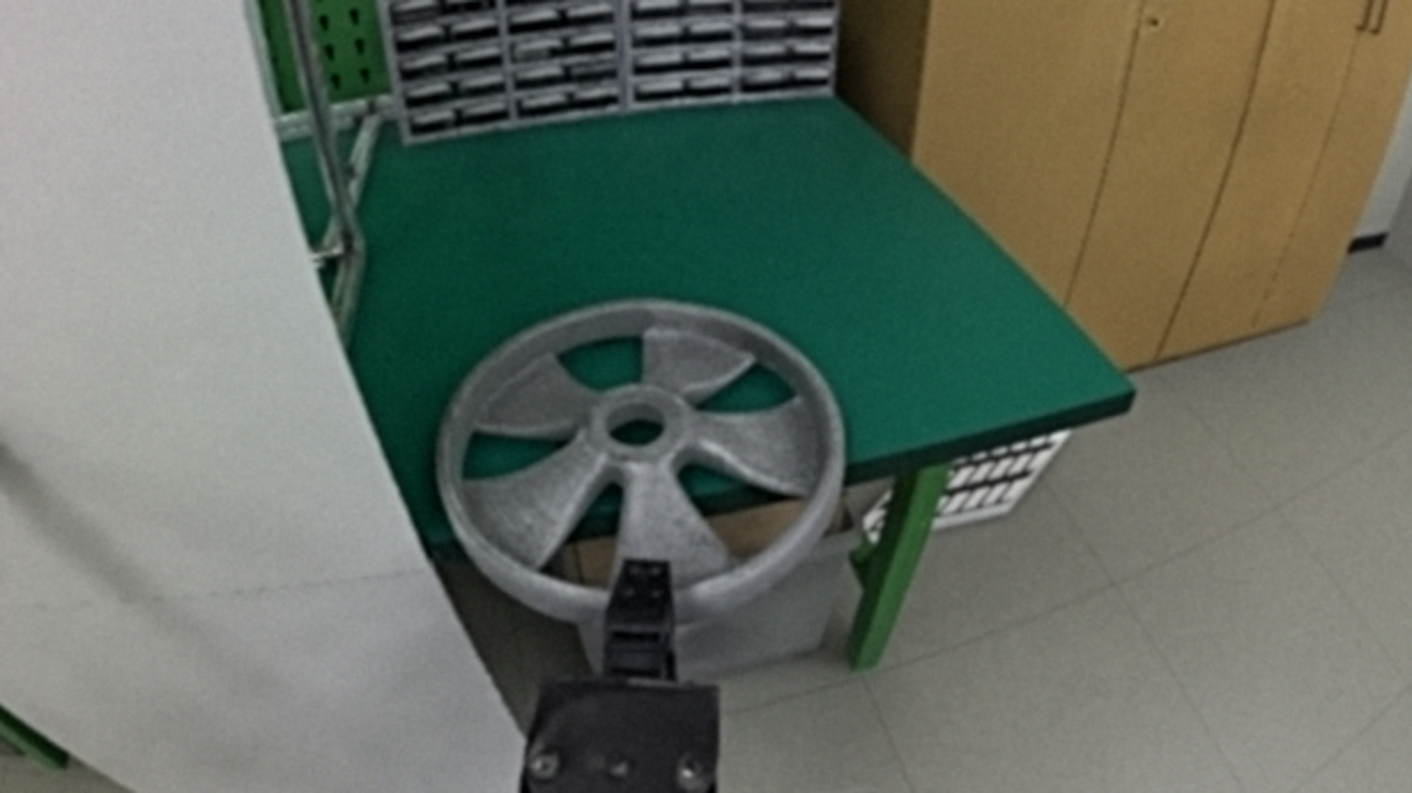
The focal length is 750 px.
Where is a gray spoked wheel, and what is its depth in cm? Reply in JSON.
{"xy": [681, 364], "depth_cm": 61.1}
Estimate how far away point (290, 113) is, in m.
1.057
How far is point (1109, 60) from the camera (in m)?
1.217
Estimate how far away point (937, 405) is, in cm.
59.0
